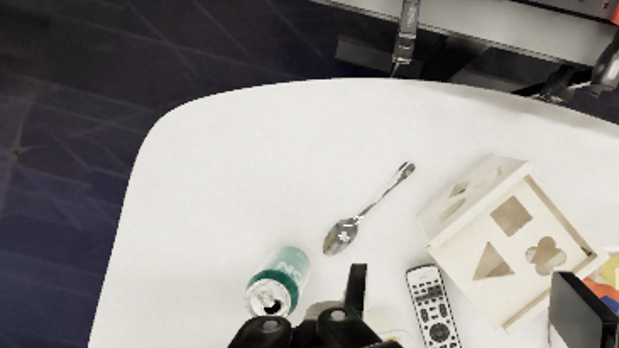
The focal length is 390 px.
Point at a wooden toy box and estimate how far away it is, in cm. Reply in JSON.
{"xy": [511, 289], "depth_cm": 44.3}
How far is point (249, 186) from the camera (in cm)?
57.5
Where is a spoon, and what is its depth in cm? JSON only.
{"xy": [330, 245], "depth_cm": 56.3}
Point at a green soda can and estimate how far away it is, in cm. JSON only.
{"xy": [290, 266], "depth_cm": 50.3}
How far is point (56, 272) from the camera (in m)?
1.384
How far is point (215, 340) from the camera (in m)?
0.597
